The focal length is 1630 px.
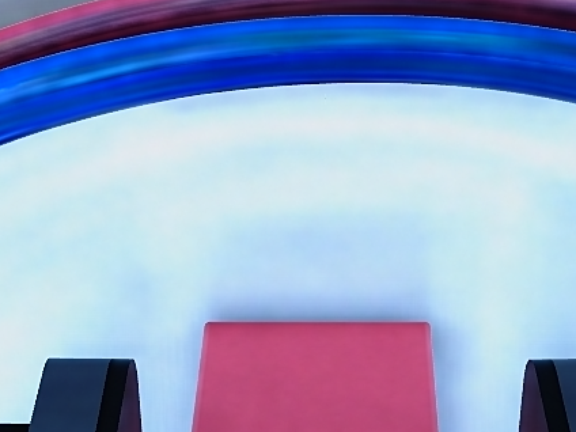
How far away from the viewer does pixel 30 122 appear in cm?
10.6

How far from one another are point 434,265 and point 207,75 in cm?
4.6

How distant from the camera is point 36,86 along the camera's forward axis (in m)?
0.102

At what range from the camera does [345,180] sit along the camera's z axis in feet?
0.453

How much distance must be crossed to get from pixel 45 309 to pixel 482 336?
0.130ft

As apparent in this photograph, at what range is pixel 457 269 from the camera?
0.144 meters

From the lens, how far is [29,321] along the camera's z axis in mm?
147

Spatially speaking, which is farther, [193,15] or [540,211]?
[540,211]

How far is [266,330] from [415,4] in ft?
0.150

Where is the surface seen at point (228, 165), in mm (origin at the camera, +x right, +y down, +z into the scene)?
(-5, -4, 135)

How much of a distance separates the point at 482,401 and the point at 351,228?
2.3cm

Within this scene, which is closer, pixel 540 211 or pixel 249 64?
pixel 249 64

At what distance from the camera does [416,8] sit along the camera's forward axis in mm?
108

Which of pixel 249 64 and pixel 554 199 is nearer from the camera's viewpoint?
pixel 249 64

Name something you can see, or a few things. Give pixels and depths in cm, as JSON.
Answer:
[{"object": "red block", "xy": [337, 412], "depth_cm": 13.5}]

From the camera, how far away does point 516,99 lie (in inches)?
4.26

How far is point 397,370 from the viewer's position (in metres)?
0.139

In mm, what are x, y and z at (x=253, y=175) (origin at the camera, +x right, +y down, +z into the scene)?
(-3, -3, 137)
